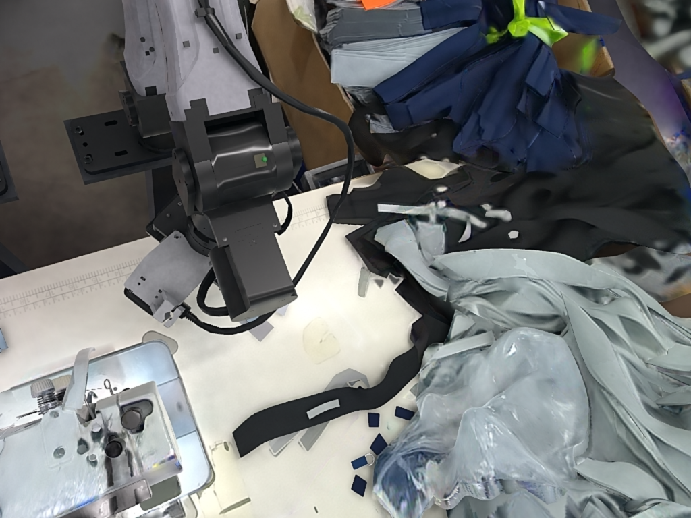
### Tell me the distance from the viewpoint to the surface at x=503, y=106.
It's about 32.4 inches away.

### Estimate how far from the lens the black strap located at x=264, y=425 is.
25.9 inches from the camera.

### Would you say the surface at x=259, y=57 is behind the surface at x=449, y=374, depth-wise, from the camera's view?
Yes

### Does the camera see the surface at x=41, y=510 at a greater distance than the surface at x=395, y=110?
No

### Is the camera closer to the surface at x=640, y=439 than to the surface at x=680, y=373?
Yes

